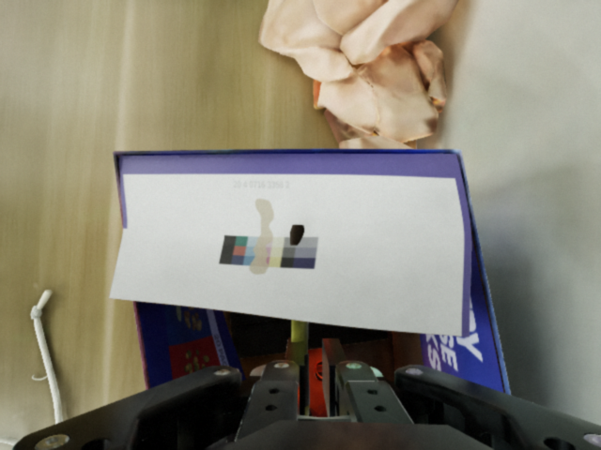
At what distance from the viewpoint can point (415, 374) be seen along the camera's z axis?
4.43 inches

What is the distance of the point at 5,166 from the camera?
1.327ft

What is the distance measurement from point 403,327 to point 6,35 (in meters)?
0.527

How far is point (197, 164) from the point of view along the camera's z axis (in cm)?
16.9

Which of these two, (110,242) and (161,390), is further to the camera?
(110,242)

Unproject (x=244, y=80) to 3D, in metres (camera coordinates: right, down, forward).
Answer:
(-0.062, -0.162, 0.410)

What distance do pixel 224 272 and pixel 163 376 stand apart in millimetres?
65

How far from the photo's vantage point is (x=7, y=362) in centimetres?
39.0

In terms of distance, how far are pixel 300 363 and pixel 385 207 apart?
0.073 metres

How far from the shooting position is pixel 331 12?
1.100ft

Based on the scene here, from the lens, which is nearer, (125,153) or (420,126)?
(125,153)

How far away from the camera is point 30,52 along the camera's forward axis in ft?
1.355

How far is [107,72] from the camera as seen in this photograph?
16.18 inches

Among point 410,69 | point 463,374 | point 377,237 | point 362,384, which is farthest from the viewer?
point 410,69

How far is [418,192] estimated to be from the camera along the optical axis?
0.157 m

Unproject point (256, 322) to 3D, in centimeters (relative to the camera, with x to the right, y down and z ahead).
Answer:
(-4.3, 9.6, 36.3)

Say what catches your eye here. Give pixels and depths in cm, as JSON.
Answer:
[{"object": "thin white cord", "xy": [56, 399], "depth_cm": 37.7}]
